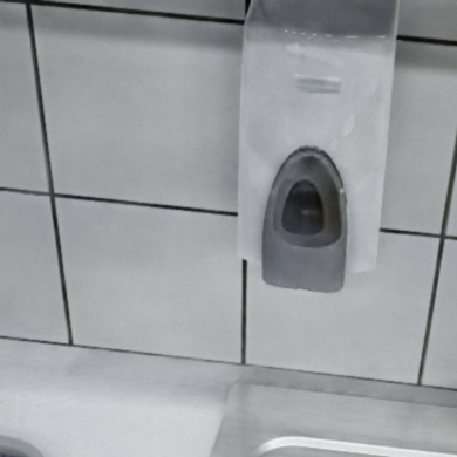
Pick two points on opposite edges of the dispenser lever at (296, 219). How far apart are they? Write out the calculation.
Real span ≈ 7.5 cm
Opposite edges: (263, 219), (348, 219)
Apparent span = 348 - 263 = 85 px
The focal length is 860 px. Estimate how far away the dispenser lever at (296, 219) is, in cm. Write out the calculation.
Depth = focal length × real span / apparent span = 860 × 7.5 / 85 = 75.9 cm
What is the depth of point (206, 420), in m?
0.910
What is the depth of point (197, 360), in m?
0.988
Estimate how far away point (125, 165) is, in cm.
85.8
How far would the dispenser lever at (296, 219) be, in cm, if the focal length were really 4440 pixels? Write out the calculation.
Depth = focal length × real span / apparent span = 4440 × 7.5 / 85 = 391.8 cm
